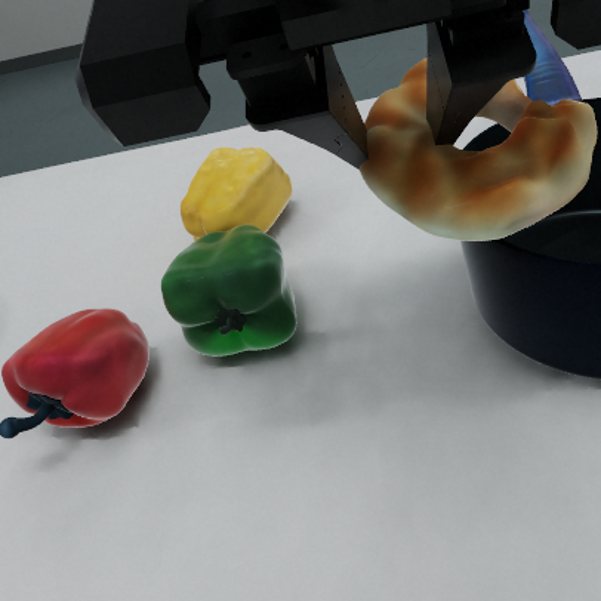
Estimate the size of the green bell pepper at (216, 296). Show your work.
Physical size ≈ 7.0 cm
Edges: (167, 309), (287, 278)
Apparent size = √((287 − 167)² + (309 − 278)²) = 124 px
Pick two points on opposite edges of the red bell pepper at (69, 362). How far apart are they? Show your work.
Physical size ≈ 6.2 cm
Edges: (63, 318), (79, 427)
Apparent size = √((79 − 63)² + (427 − 318)²) = 110 px
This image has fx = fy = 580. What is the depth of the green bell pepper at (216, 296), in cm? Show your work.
Distance = focal length × physical size ÷ apparent size = 580 × 7.0 ÷ 124 = 32.7 cm
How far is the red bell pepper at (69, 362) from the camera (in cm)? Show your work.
Distance = focal length × physical size ÷ apparent size = 580 × 6.2 ÷ 110 = 32.7 cm
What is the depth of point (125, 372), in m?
0.329
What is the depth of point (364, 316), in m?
0.378
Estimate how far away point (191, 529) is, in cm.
28.1
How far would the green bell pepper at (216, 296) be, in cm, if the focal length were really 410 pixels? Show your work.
Distance = focal length × physical size ÷ apparent size = 410 × 7.0 ÷ 124 = 23.1 cm
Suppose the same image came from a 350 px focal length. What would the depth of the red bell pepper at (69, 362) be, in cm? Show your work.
Distance = focal length × physical size ÷ apparent size = 350 × 6.2 ÷ 110 = 19.7 cm
